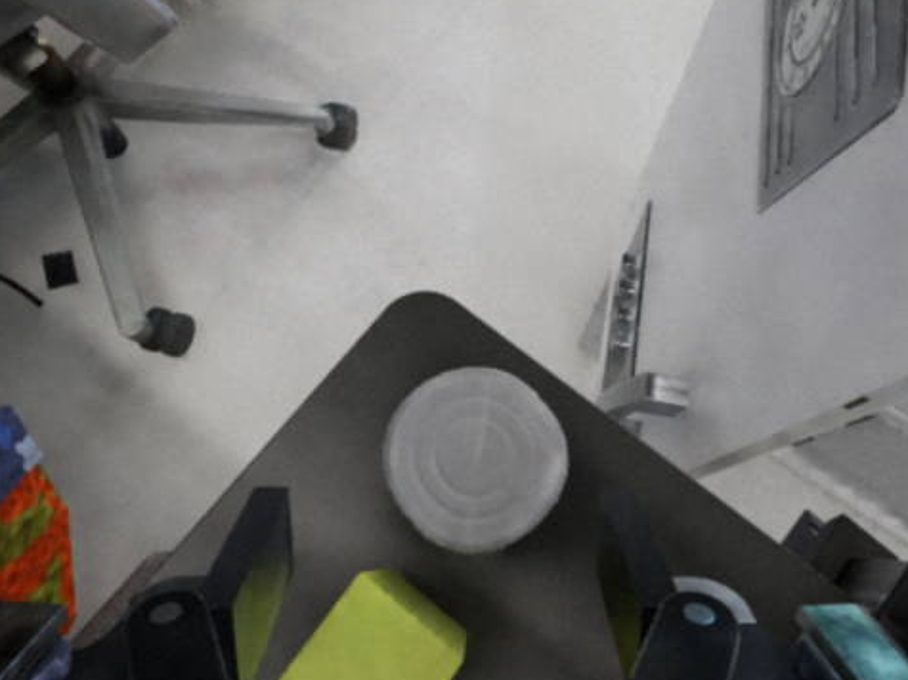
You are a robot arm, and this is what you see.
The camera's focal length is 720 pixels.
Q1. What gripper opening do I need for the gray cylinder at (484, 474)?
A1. around 4.3 centimeters

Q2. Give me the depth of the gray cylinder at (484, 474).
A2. around 17.2 centimeters

